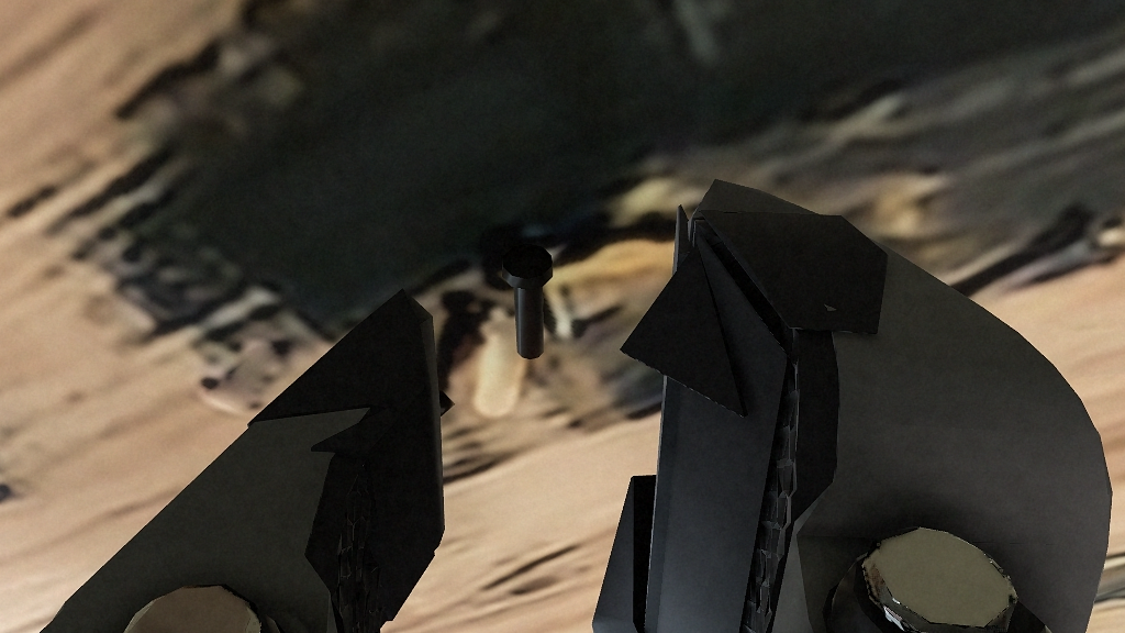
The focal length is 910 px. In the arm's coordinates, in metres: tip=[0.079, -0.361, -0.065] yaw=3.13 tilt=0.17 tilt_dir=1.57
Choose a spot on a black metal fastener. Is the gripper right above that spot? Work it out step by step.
Black metal fastener: pixel (533, 271)
Spot straight below the gripper: (535, 300)
Error right in the image ~ 0.000 m
Error up in the image ~ 0.005 m
Image right, in the arm's axes = (cos(yaw), sin(yaw)) = (cos(3.13), sin(3.13)) = (-1.000, 0.012)
Image up, in the arm's axes = (-sin(yaw), cos(yaw)) = (-0.012, -1.000)
Move = error right * image right + error up * image up = 0.000 * (-1.000, 0.012) + 0.005 * (-0.012, -1.000) = (0.000, -0.005) m
Goal = tip + move = (0.079, -0.361) + (0.000, -0.005) = (0.079, -0.366) m
Distance to move = sqrt(0.000**2 + (-0.005)**2) = 0.005 m
Lined up (within 0.02 m)? 0.005 < 0.02, so yes
